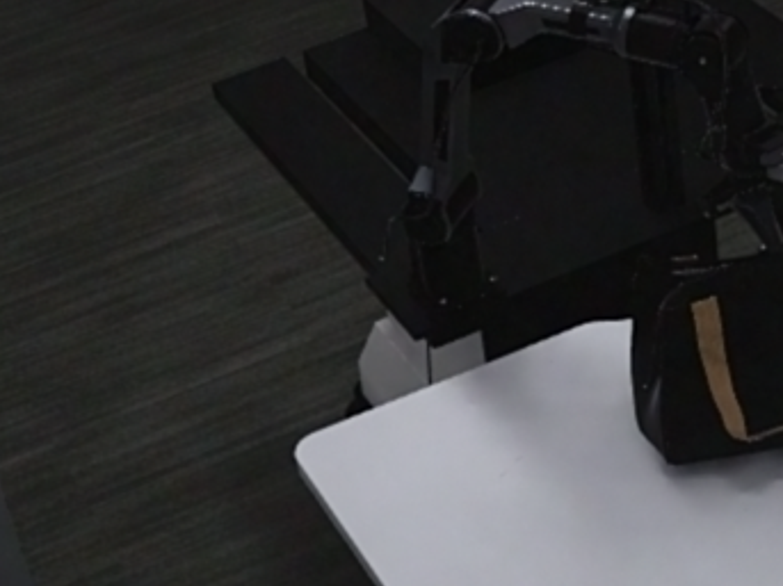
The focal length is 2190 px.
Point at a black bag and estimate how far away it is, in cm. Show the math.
Location: (781, 336)
Opposite edges: (736, 257), (772, 448)
Apparent span = sqrt((772 - 736)**2 + (448 - 257)**2) = 194 px
Real span ~ 20.8 cm
Distance from the camera = focal length * real span / apparent span = 2190 * 20.8 / 194 = 234.8 cm
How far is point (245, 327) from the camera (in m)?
3.982
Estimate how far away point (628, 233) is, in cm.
268.9
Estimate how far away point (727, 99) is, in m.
2.224
